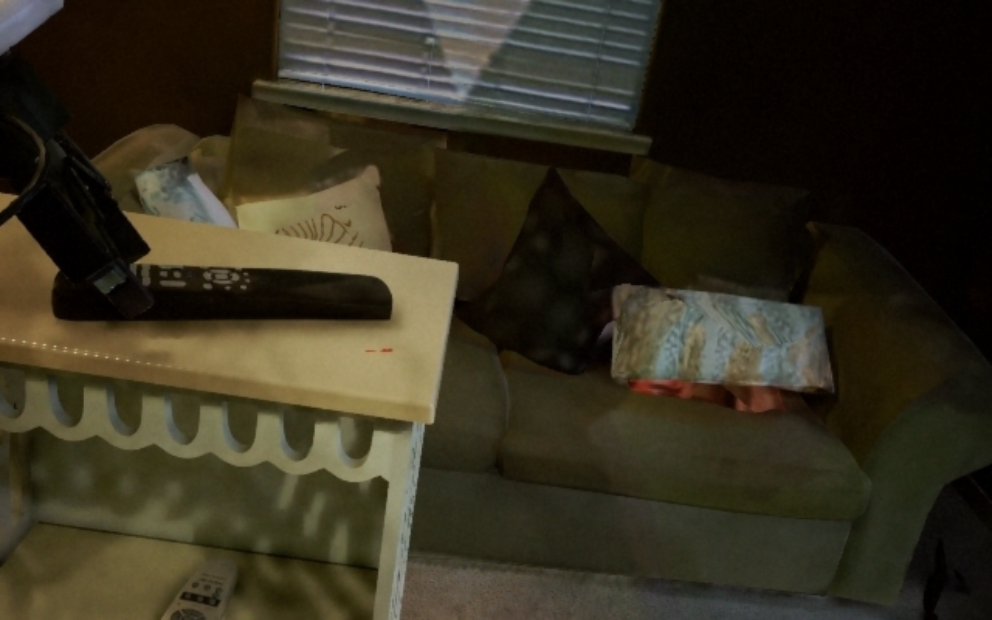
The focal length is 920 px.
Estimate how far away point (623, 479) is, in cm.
205.3
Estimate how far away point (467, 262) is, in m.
2.437
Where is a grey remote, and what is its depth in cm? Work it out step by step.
Position in the image: (208, 582)
Opposite edges: (186, 582), (226, 609)
Size in the image = sqrt((226 - 186)^2 + (609 - 582)^2) = 48 px
Actual size: about 4.7 cm
Distance from the camera = focal length * actual size / size in the image = 920 * 4.7 / 48 = 90.1 cm
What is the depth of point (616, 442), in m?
2.061
